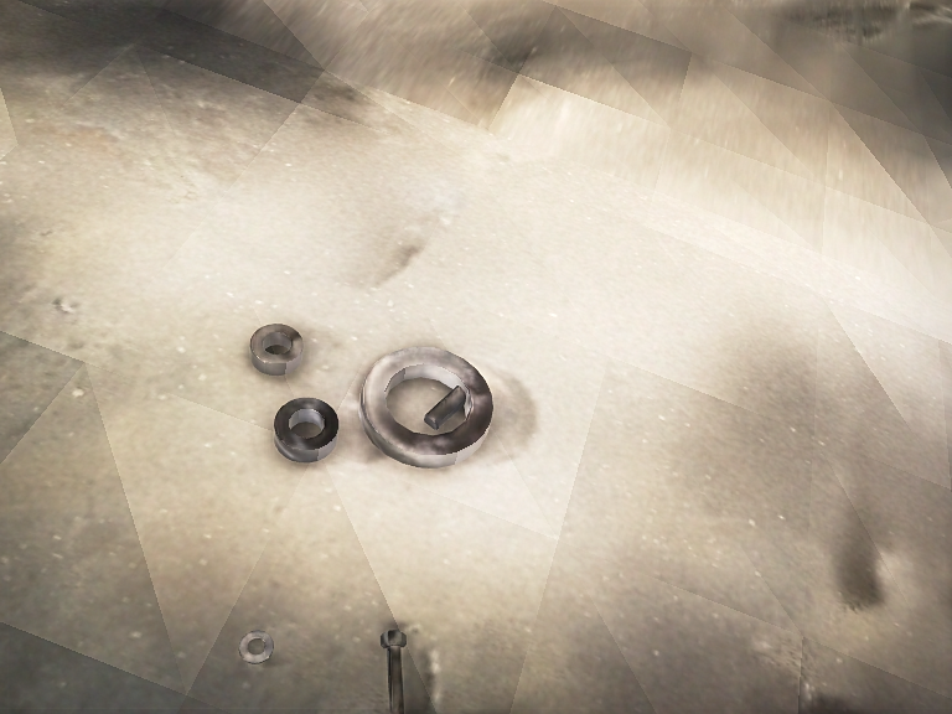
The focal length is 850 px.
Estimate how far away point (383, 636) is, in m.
0.350
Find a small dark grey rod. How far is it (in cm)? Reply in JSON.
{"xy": [448, 402], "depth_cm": 42.2}
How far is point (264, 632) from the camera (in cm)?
34.3
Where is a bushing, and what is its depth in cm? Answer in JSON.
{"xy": [268, 335], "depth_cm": 42.5}
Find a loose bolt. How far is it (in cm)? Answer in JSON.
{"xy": [396, 643], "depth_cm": 34.7}
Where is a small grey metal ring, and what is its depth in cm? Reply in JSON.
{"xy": [258, 658], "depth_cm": 33.6}
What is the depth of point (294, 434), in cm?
38.9
